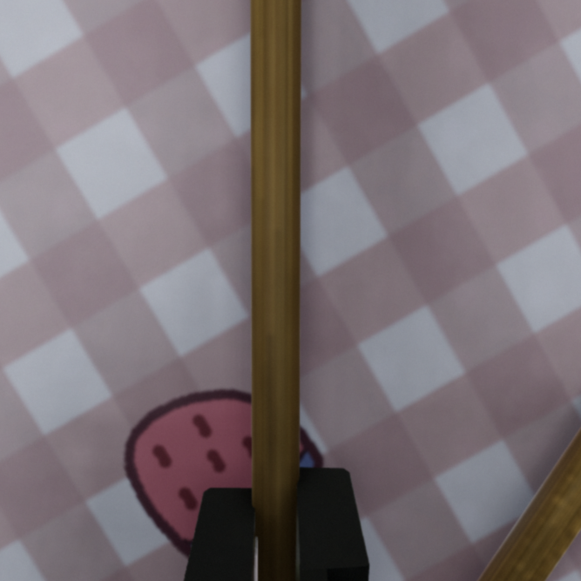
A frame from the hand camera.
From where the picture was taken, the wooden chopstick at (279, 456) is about 9.6 centimetres away.
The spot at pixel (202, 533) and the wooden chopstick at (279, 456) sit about 1.4 centimetres from each other.
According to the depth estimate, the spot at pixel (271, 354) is 9.4 centimetres from the camera.
